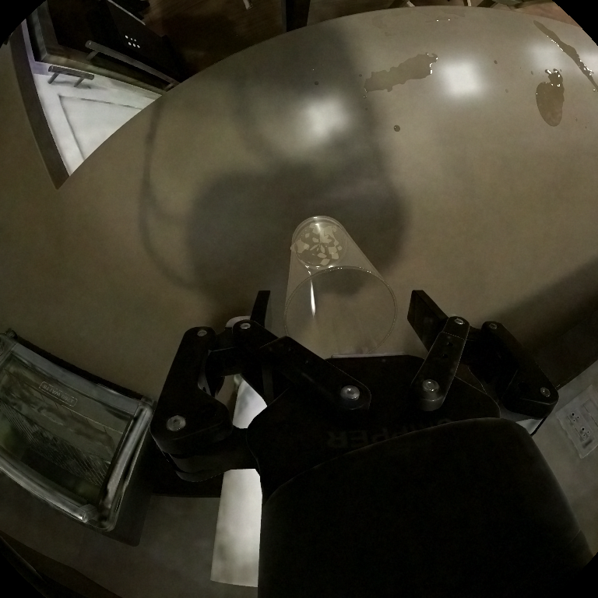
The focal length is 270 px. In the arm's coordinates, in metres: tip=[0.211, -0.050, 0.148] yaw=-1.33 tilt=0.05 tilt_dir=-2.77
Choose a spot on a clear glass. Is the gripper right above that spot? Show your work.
Clear glass: at (345, 322)
Where the gripper would land: (321, 234)
Gap right in the image ≈ 0.013 m
Gap up in the image ≈ -0.045 m
Image right, in the arm's axes = (cos(yaw), sin(yaw)) = (cos(-1.33), sin(-1.33)) = (0.238, -0.971)
Image up, in the arm's axes = (-sin(yaw), cos(yaw)) = (0.971, 0.238)
Move = gap right * image right + gap up * image up = 0.013 * (0.238, -0.971) + (-0.045) * (0.971, 0.238) = (-0.041, -0.023) m
Target = tip + move = (0.211, -0.050) + (-0.041, -0.023) = (0.170, -0.073) m
Distance to move = sqrt((-0.041)^2 + (-0.023)^2) = 0.047 m
Lined up (within 0.02 m)? 0.047 >= 0.02, so no
